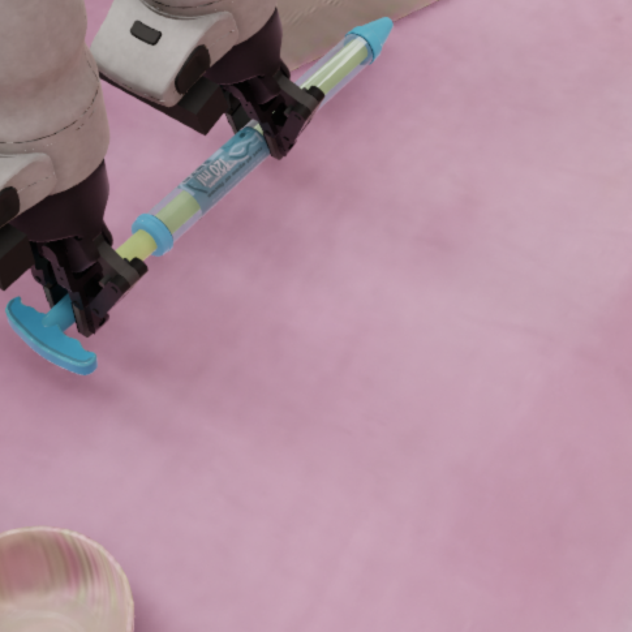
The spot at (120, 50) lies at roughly 84 cm from the camera.
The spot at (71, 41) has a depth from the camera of 71 cm.
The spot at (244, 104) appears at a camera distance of 95 cm.
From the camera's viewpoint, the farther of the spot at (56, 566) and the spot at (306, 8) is the spot at (306, 8).
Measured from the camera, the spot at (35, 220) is 80 cm away.
